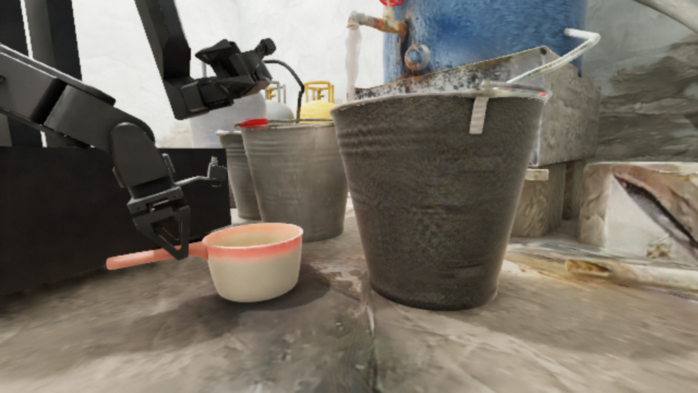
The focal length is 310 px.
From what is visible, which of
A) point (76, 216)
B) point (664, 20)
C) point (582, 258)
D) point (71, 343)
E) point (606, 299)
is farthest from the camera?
point (664, 20)

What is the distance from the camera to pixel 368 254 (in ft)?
1.680

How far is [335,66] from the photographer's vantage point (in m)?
2.190

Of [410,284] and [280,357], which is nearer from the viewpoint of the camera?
[280,357]

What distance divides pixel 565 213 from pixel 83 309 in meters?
1.246

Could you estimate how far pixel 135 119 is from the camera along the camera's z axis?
0.414 m

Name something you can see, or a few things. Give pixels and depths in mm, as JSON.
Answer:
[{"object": "grey metal bucket", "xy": [405, 200], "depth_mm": 416}, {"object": "plastic scoop", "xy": [251, 257], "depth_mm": 468}, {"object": "white hose", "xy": [579, 50], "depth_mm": 594}, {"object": "tap pipe", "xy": [358, 22], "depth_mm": 810}]

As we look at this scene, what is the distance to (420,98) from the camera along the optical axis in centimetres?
36.5

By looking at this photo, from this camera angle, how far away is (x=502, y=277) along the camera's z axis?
56.9 centimetres

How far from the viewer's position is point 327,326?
42.0cm

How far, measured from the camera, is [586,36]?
699 millimetres

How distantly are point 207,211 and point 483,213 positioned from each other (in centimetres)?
64.6

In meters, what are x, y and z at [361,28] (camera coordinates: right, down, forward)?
(0.080, -1.067, 1.981)

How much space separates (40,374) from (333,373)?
12.55 inches

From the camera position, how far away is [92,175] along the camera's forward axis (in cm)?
53.6

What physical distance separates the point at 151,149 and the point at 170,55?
23.40 inches

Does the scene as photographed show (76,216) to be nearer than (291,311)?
No

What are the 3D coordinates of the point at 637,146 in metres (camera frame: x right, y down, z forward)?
(1.038, -0.179, 1.118)
